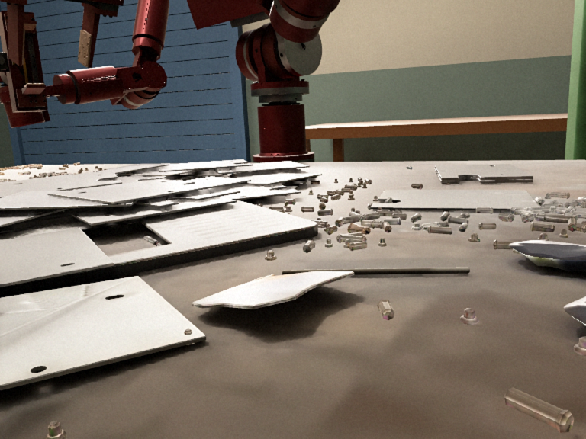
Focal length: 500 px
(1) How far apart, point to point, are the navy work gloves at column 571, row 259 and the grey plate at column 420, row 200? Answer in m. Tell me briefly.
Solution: 0.13 m or so.
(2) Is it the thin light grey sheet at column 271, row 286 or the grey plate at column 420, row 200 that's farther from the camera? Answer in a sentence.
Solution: That's the grey plate.
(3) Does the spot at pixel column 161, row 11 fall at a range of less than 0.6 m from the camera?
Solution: no
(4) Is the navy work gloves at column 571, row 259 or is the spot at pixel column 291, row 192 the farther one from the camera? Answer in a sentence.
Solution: The spot at pixel column 291, row 192 is farther.
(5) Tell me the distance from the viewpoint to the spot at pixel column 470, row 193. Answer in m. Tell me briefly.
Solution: Roughly 0.29 m from the viewpoint.
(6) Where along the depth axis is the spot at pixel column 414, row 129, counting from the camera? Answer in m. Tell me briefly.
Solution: Close to 1.70 m.
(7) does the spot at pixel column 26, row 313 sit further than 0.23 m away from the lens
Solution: no
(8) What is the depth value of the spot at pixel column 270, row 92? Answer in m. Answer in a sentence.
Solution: It's 0.99 m away.
